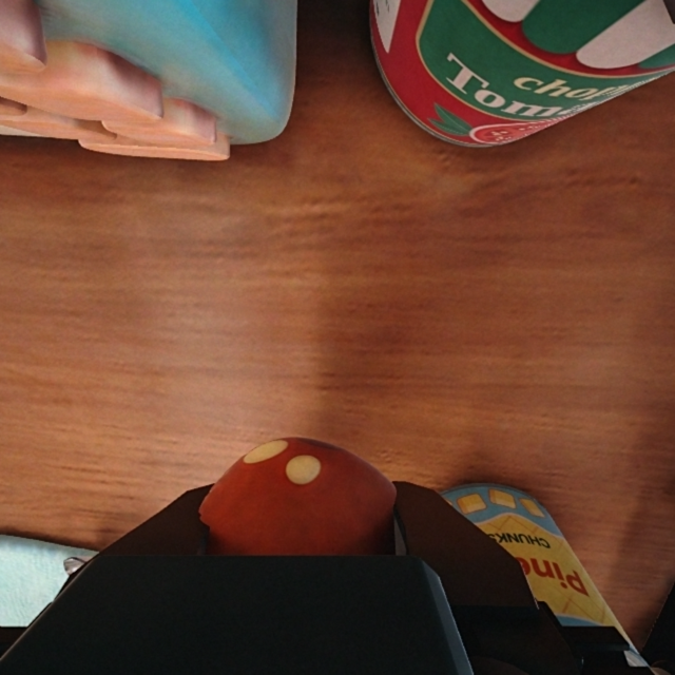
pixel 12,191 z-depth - 12 centimetres
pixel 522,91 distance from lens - 6 centimetres
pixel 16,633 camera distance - 6 centimetres
